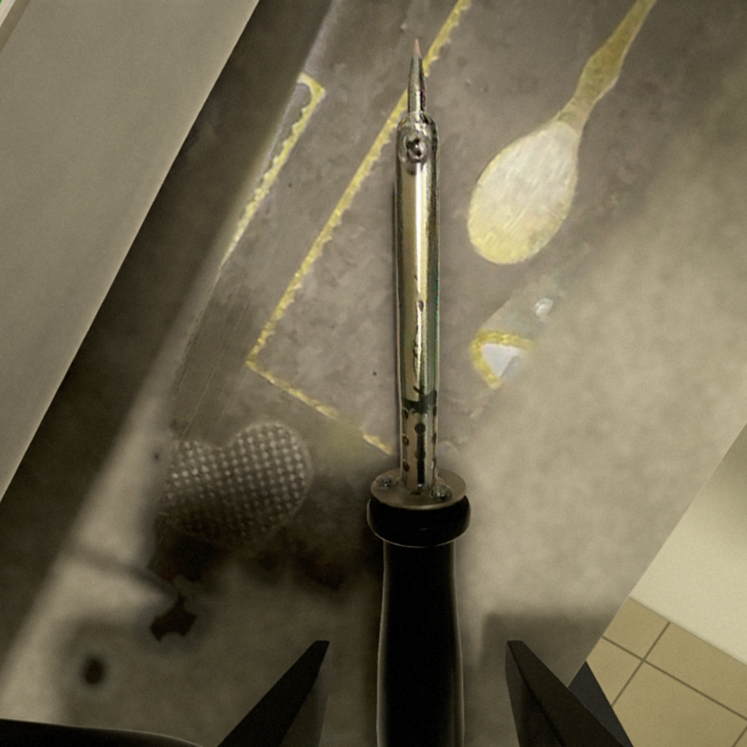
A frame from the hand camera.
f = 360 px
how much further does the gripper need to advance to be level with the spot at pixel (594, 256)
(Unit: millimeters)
around 13 mm
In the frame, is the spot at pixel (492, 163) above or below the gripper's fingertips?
above
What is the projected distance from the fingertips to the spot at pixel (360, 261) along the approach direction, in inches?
around 0.5 in
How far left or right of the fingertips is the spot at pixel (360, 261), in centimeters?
left: 1.6 cm
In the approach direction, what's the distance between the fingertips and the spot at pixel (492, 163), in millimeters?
around 13 mm
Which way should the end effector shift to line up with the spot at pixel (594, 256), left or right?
right
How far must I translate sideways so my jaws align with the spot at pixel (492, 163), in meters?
right: 0.020 m
